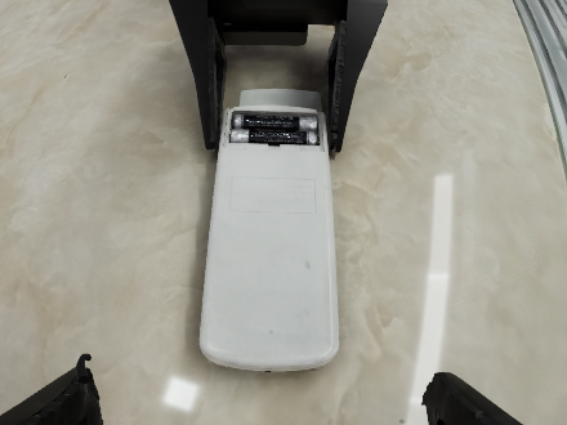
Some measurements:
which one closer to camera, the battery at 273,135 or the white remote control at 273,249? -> The white remote control
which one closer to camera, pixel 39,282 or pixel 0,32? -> Pixel 39,282
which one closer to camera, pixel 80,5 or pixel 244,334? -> Pixel 244,334
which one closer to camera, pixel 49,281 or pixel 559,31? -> Pixel 49,281
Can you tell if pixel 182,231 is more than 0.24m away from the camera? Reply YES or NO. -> NO
